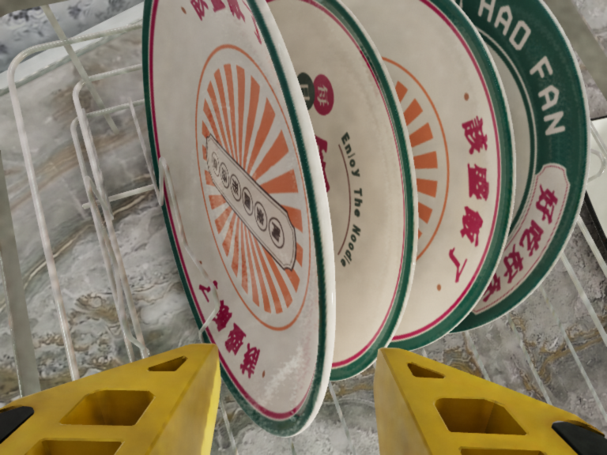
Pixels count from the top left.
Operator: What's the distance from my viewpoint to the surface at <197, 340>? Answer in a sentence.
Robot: From the viewpoint of this photo, the surface at <197, 340> is 29 cm away.
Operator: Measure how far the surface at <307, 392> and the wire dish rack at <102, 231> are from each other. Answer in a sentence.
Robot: The 3D distance between the surface at <307, 392> and the wire dish rack at <102, 231> comes to 13 cm.
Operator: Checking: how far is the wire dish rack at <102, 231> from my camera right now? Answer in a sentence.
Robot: In this image, the depth of the wire dish rack at <102, 231> is roughly 21 cm.
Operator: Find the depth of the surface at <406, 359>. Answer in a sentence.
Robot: The surface at <406, 359> lies at roughly 9 cm from the camera.
